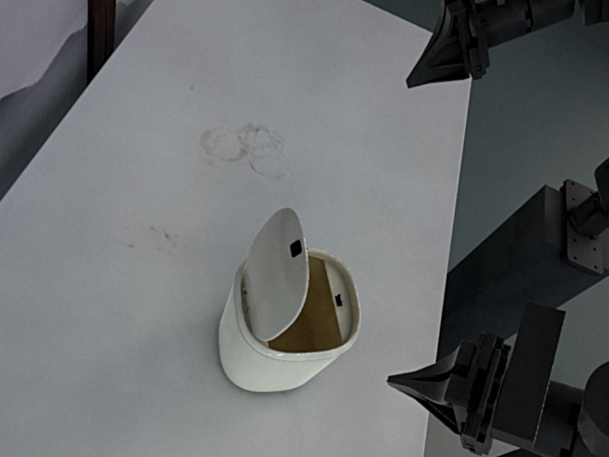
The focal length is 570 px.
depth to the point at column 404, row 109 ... 1.07 m.
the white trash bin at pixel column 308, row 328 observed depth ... 0.75 m.
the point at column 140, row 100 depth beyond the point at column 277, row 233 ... 0.33 m.
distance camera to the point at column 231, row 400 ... 0.67 m.
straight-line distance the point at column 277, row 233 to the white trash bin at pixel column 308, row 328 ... 0.24 m.
